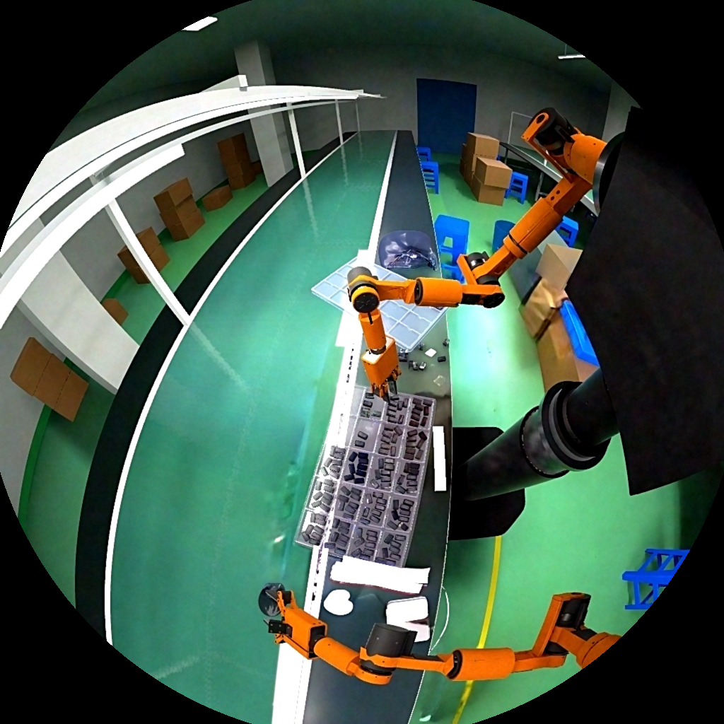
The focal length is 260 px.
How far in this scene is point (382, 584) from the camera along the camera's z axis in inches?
19.15

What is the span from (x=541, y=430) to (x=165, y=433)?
3.651 ft

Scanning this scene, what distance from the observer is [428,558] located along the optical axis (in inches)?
20.37

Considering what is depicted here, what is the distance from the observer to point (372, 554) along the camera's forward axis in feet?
1.73

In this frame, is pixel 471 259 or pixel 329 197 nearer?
pixel 471 259

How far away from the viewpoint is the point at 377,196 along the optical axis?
163.0 cm

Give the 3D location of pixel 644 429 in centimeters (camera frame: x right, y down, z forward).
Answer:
(25.9, 6.2, 13.1)

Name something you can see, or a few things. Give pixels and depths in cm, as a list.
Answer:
- dark plastic bag (393, 255): 112.7 cm
- compartment tray (366, 498): 61.0 cm
- white label strip (438, 444): 68.6 cm

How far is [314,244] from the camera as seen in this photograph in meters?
1.29

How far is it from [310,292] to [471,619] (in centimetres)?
183.9

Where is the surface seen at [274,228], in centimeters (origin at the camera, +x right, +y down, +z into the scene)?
(-56.8, -87.2, 147.9)

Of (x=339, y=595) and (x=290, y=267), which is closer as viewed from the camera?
(x=339, y=595)

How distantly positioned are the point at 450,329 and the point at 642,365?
173.4 cm

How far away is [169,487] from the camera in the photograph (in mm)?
642

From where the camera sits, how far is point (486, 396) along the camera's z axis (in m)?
1.50

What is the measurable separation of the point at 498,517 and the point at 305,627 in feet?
2.73

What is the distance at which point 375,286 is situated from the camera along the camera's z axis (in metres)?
0.48

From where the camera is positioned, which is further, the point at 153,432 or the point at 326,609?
the point at 153,432
